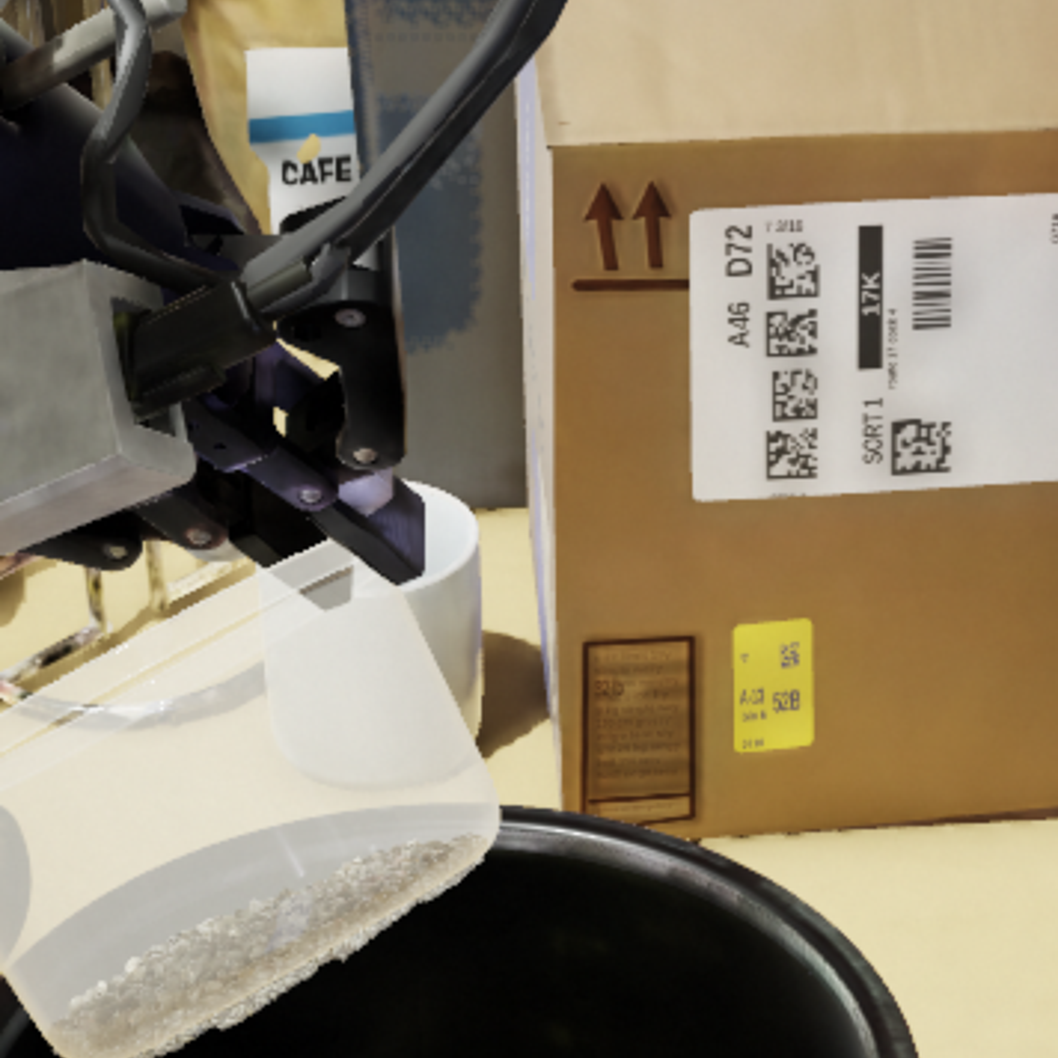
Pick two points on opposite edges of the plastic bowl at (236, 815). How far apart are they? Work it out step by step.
Real size ≈ 7.9 cm
Edge pixels: (124, 643), (303, 964)
Apparent size = √((303 - 124)² + (964 - 643)²) = 368 px
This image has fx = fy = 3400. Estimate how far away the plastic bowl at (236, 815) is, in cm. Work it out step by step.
Distance from the camera = focal length · real size / apparent size = 3400 · 7.9 / 368 = 73.0 cm
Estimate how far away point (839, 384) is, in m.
1.076
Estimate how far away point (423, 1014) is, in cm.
94.6
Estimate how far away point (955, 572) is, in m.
1.117
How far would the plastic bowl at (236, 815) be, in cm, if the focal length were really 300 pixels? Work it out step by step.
Distance from the camera = focal length · real size / apparent size = 300 · 7.9 / 368 = 6.4 cm
